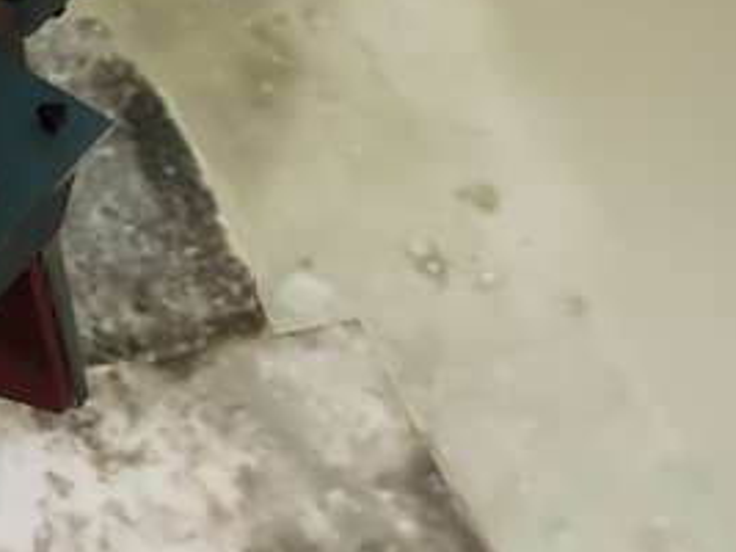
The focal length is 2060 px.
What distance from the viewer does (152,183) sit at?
0.398 meters

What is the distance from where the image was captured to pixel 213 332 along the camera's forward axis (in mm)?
377

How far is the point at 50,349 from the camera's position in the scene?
12.49 inches

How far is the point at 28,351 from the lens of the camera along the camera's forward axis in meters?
0.319

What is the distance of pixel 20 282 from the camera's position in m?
0.309

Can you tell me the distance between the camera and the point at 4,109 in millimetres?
234

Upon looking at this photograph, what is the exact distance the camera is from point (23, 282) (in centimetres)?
30.9

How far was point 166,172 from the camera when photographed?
0.401m
